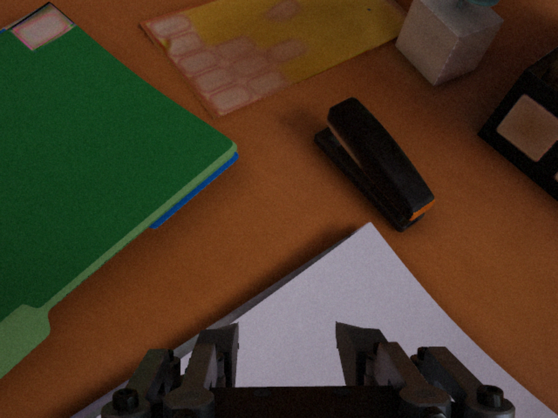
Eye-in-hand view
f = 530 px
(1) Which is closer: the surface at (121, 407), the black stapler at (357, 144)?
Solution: The surface at (121, 407).
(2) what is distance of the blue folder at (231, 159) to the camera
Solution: 17.4 in.
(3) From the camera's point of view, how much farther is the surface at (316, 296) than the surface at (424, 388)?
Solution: 10.9 in.
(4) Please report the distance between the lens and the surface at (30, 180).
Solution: 16.3 in.
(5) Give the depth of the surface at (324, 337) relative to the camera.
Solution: 15.2 in.
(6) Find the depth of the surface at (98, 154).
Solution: 17.1 in.
